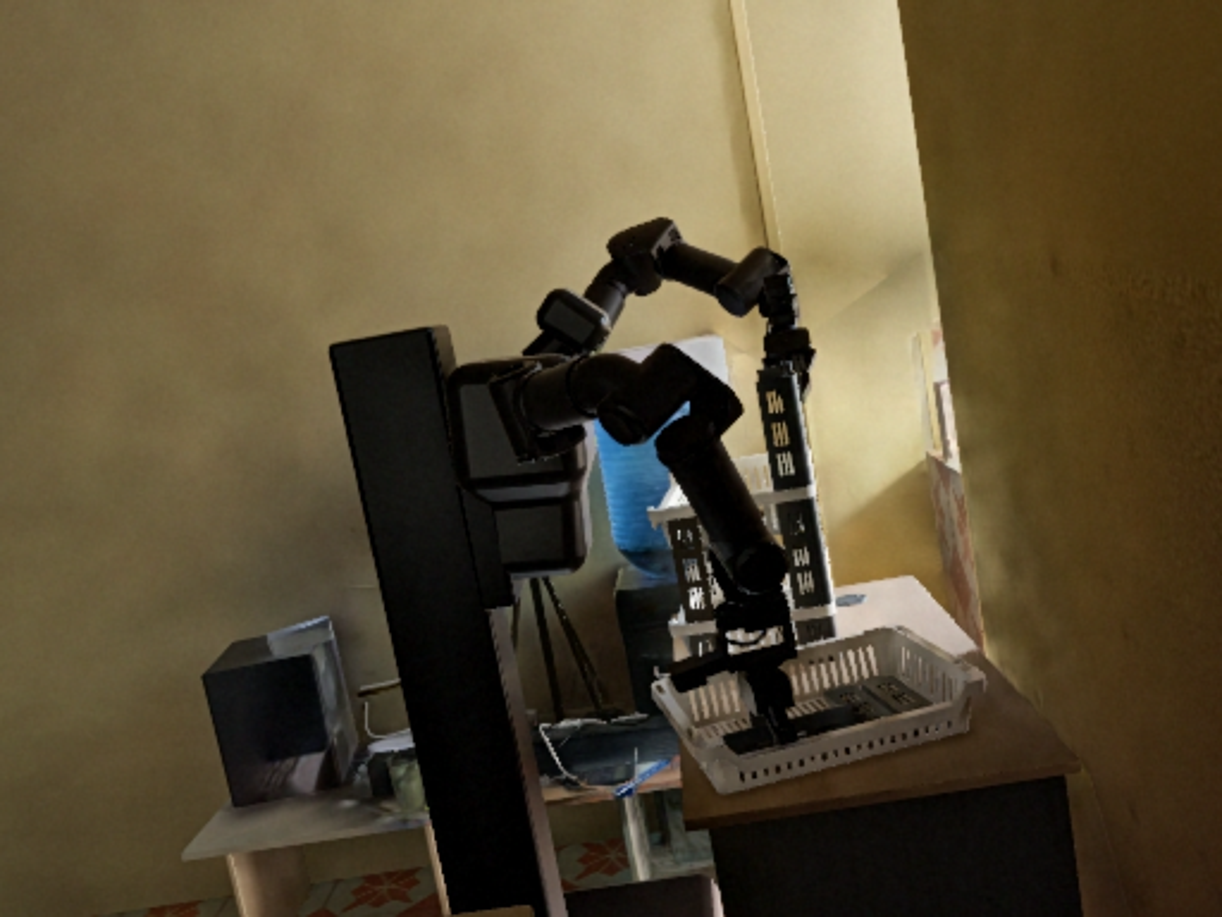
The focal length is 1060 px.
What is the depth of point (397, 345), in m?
1.73
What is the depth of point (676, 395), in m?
1.31
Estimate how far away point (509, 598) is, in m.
1.76
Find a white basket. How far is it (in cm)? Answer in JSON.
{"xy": [960, 674], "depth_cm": 146.9}
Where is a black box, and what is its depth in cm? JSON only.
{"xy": [266, 748], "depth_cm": 251.8}
